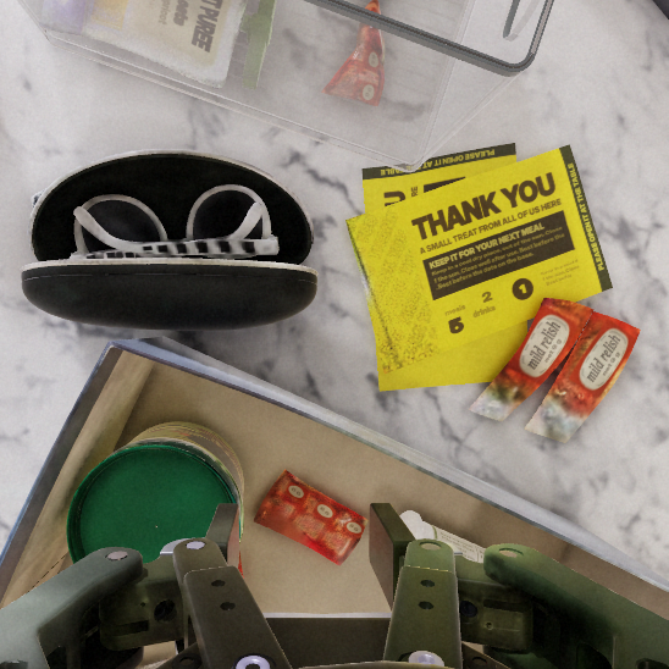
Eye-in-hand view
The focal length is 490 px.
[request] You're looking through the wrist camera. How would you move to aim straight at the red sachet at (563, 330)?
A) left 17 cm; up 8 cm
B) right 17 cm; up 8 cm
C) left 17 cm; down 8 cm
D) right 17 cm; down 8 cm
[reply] B
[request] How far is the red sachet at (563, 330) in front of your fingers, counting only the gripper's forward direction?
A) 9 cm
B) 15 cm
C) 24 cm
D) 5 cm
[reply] B
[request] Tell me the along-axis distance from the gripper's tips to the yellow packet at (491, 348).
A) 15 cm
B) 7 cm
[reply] A
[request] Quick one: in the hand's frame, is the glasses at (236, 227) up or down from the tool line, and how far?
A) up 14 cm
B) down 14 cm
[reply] A
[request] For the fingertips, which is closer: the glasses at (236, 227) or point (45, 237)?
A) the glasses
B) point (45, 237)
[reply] A
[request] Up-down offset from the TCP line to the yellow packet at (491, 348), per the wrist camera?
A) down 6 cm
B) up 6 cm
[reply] B
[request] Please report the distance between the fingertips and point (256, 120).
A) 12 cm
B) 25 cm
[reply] B
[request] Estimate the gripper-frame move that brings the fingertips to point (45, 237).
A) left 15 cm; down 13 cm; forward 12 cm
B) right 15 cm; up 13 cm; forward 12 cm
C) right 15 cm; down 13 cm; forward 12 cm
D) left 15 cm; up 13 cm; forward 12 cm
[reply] D
